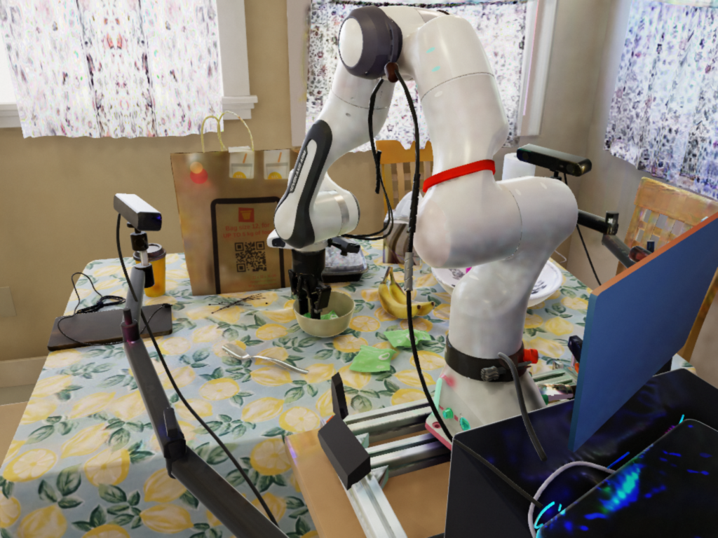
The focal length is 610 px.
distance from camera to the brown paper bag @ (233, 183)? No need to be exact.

approx. 1.5 m

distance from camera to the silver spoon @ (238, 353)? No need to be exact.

approx. 1.4 m

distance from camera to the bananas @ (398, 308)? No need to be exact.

approx. 1.5 m

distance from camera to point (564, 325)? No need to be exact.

approx. 1.5 m

